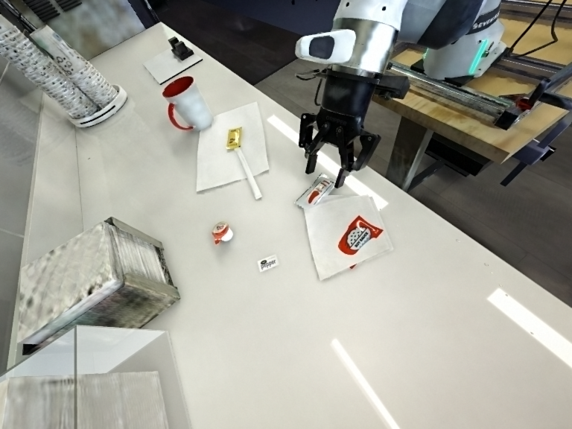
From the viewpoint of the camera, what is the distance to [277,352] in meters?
0.302

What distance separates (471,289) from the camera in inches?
11.33

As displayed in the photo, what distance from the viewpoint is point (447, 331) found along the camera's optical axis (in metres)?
0.271

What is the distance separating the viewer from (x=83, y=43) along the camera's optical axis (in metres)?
1.207

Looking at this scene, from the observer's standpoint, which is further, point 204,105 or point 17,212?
point 204,105

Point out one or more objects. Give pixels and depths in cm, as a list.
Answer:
- napkin holder (143,293): 31.1 cm
- white paper napkin (334,214): 38.5 cm
- round white tray (109,112): 79.4 cm

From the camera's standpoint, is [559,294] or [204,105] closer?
[204,105]

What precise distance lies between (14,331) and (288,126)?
59.5 centimetres

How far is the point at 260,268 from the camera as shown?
1.210 feet

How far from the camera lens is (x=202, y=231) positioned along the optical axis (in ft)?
1.442

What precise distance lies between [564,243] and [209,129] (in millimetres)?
1618

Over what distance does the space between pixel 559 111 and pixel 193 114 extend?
930 millimetres

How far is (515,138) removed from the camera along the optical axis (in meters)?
0.528

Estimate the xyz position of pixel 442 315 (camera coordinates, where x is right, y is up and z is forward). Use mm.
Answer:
(205, -132, 281)

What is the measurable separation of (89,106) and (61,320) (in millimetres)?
877

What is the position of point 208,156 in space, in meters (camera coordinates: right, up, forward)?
(-0.200, 0.148, 0.551)

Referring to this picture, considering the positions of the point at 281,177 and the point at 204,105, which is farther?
the point at 204,105

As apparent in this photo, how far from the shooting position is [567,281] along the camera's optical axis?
36.87 inches
